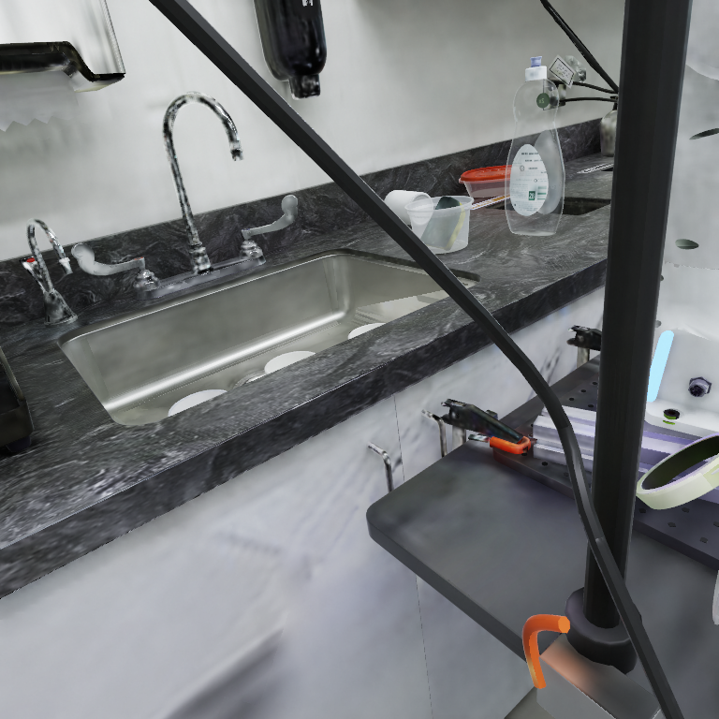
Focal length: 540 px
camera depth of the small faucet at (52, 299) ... 82.7 centimetres.
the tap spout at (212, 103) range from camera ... 80.0 centimetres.
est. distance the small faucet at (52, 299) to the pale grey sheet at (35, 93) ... 28.7 centimetres.
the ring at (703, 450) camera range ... 45.4 centimetres.
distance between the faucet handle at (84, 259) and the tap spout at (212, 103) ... 30.7 centimetres.
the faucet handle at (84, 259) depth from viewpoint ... 82.4 centimetres.
